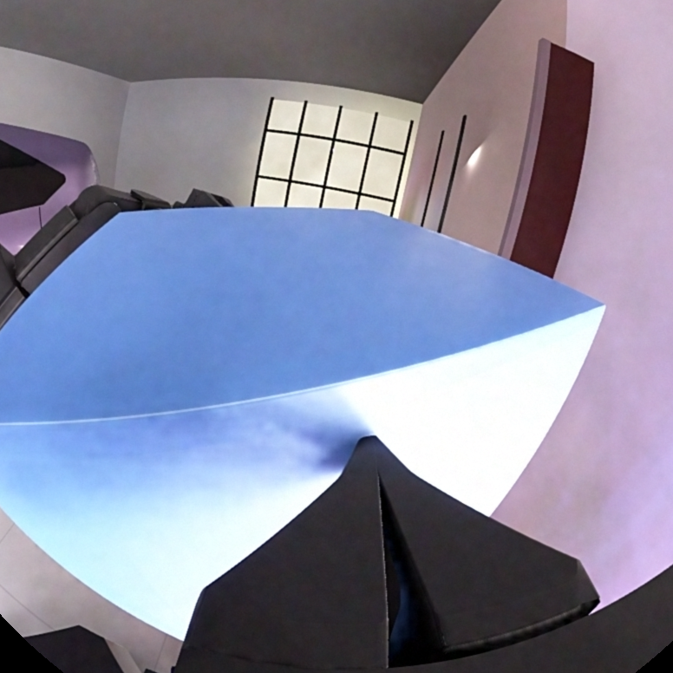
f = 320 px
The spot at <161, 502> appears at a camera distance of 7.1 cm.
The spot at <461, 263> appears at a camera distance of 19.1 cm.
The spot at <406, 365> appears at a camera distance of 8.6 cm.
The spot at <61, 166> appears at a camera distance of 110.4 cm.
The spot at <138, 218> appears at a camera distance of 23.1 cm.
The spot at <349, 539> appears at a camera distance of 3.8 cm.
